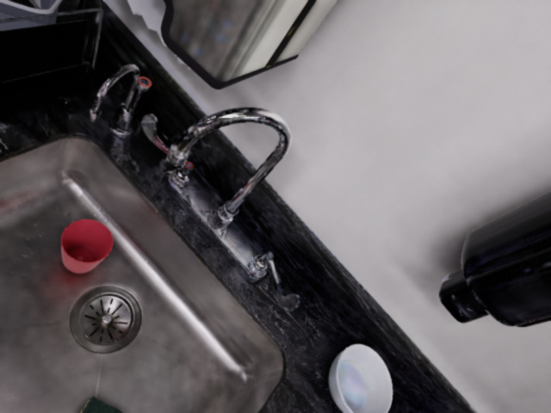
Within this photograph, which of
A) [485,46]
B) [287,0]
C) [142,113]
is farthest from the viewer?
[142,113]

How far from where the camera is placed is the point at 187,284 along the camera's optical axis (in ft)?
2.319

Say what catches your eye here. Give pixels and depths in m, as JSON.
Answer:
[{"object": "faucet spout", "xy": [185, 144], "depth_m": 0.429}, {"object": "red cup", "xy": [82, 239], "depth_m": 0.677}, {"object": "sink strainer", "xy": [114, 315], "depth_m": 0.684}, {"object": "faucet handle", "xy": [148, 120], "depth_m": 0.596}, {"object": "white bowl", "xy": [359, 385], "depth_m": 0.658}]

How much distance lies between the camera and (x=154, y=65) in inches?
25.70

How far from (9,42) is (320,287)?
0.586 m

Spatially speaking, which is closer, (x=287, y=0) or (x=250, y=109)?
(x=287, y=0)

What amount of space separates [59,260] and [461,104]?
2.171 ft

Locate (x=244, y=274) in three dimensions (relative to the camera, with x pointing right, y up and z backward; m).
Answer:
(-0.052, -0.115, -0.650)

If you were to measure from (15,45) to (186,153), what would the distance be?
284 millimetres

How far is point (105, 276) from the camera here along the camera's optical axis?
2.258ft

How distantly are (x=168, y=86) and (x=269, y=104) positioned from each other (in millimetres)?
197

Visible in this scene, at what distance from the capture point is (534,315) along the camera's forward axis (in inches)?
15.07

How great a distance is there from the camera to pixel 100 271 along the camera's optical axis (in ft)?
2.257

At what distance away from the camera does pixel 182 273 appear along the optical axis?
69.7cm

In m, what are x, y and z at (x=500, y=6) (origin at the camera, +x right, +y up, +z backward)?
(0.220, 0.195, -0.372)

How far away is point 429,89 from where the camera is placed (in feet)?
1.455

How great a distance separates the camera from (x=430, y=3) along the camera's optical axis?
1.321 feet

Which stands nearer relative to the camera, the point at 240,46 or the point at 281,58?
the point at 240,46
